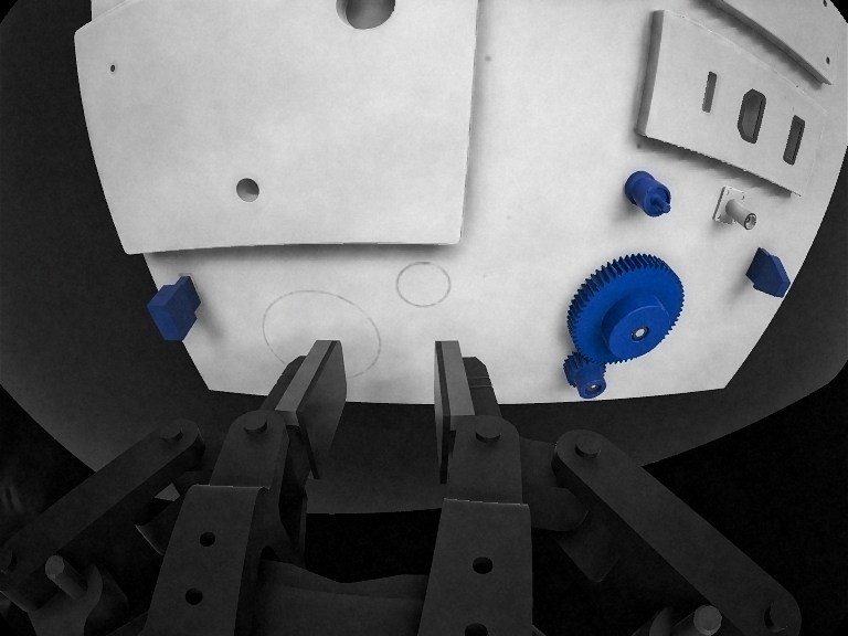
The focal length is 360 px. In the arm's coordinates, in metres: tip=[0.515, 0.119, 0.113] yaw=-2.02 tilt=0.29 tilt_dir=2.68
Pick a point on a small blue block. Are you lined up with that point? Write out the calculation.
Small blue block: pixel (767, 277)
Where the gripper would land: (398, 271)
Error right in the picture ≈ 0.191 m
Error up in the picture ≈ 0.016 m
Picture right, in the arm's axes = (cos(yaw), sin(yaw)) = (cos(-2.02), sin(-2.02)) = (-0.434, -0.901)
Picture up, in the arm's axes = (-sin(yaw), cos(yaw)) = (0.901, -0.434)
Move = error right × picture right + error up × picture up = 0.191 × (-0.434, -0.901) + 0.016 × (0.901, -0.434) = (-0.068, -0.179) m
New position = tip + move = (0.515, 0.119) + (-0.068, -0.179) = (0.447, -0.060) m
Distance to move = √((-0.068)² + (-0.179)²) = 0.191 m
Lined up (within 0.02 m)? 0.191 ≥ 0.02, so no
